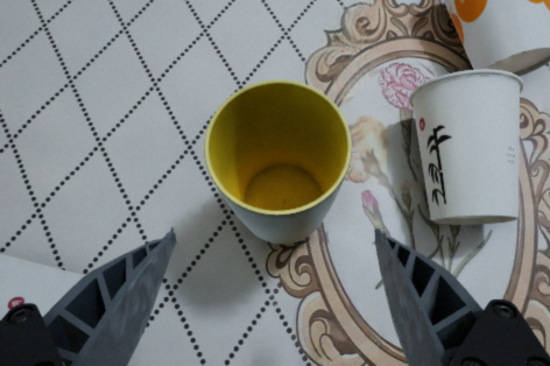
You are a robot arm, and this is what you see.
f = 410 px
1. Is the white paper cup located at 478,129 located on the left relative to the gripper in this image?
No.
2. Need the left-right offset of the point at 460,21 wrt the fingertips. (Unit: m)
Right by 0.133 m.
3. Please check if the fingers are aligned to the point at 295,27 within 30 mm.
No.
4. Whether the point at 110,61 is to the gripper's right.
No.
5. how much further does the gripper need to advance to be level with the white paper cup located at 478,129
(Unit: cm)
About 9.4 cm.
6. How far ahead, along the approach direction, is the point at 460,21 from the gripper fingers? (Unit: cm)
About 19.0 cm.
